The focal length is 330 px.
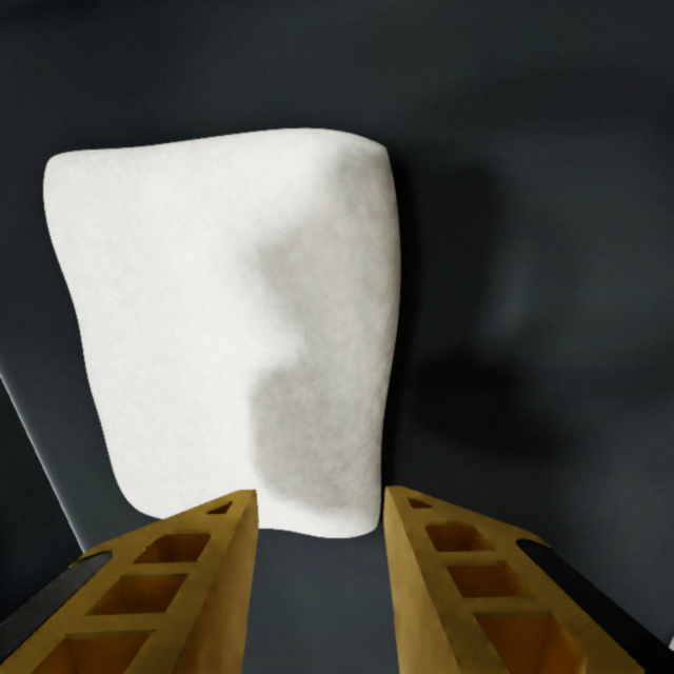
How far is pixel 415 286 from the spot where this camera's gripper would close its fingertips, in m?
0.079

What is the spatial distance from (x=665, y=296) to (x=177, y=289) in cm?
17.1

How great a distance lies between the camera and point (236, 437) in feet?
0.436

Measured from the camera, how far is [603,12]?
93 millimetres

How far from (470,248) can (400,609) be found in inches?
4.21

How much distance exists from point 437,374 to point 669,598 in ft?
0.527

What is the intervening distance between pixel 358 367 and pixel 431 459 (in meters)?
0.062

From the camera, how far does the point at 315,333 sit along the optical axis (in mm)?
115

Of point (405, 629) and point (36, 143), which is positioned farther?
point (36, 143)

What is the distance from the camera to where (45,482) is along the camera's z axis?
198mm

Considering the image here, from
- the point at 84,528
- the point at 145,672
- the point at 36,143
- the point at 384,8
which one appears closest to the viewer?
the point at 145,672

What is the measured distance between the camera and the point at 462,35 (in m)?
0.098

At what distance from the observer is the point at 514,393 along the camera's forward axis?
132 mm

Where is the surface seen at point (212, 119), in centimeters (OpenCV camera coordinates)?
(-4.3, -7.6, 11.3)

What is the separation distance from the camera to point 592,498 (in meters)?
0.142

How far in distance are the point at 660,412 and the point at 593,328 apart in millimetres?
46

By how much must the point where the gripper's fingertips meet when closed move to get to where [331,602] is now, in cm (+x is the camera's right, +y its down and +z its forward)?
(0.1, 10.5, 9.4)

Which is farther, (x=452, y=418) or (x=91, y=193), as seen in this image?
(x=452, y=418)

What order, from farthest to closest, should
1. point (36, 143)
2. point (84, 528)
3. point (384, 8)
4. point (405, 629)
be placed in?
point (84, 528)
point (36, 143)
point (384, 8)
point (405, 629)

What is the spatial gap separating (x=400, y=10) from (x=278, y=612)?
0.922 ft

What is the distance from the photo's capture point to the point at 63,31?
0.110 metres

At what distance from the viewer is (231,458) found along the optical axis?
0.137 m

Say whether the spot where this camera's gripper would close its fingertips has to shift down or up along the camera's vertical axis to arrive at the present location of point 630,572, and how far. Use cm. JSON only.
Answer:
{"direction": "down", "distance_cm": 6.5}

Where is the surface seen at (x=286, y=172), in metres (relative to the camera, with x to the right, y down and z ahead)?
(-0.015, -0.051, 0.101)

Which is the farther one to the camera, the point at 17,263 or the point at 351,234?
the point at 17,263

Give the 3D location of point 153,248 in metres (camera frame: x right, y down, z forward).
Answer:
(-0.063, -0.031, 0.112)

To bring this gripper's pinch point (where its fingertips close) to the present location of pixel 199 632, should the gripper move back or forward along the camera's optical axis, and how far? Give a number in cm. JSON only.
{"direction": "back", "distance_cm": 4.4}
